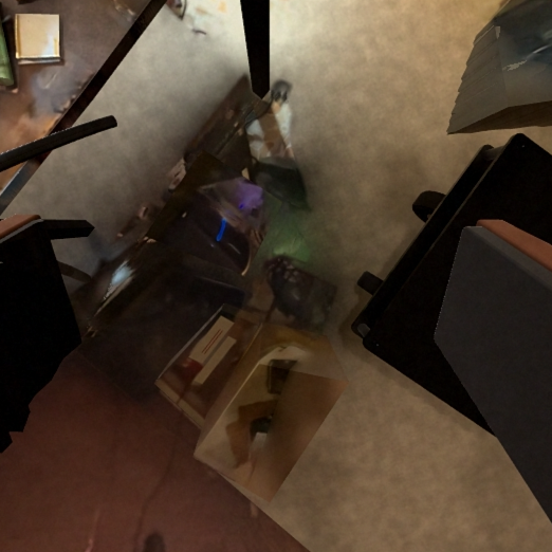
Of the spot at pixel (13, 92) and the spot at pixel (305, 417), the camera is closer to the spot at pixel (13, 92).
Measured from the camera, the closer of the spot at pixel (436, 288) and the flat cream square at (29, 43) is the flat cream square at (29, 43).
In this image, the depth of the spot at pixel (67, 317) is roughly 2.6 in.
